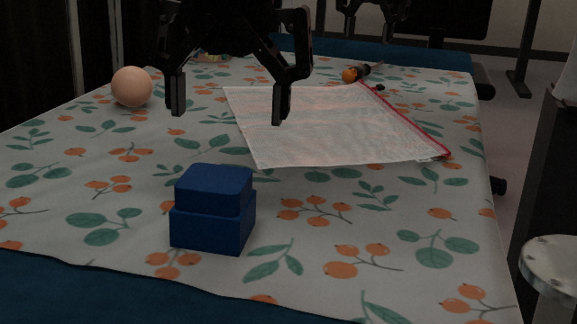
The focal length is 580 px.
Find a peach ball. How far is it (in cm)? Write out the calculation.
Location: (134, 94)
Opposite edges: (117, 71), (146, 101)
Apparent size = sqrt((146 - 117)^2 + (101 - 71)^2) = 42 px
True size ≈ 5.9 cm
Distance from the camera = focal length * true size / apparent size = 580 * 5.9 / 42 = 81.5 cm
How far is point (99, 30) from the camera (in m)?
1.29
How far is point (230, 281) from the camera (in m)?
0.47
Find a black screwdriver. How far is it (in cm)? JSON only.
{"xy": [352, 74], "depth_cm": 102.5}
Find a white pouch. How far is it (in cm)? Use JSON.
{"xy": [329, 121], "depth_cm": 82.9}
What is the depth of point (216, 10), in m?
0.48
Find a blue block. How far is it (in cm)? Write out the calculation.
Location: (208, 213)
Opposite edges: (206, 251), (220, 164)
Apparent size = sqrt((220 - 206)^2 + (251 - 164)^2) = 88 px
True size ≈ 8.1 cm
Distance from the camera = focal length * true size / apparent size = 580 * 8.1 / 88 = 53.4 cm
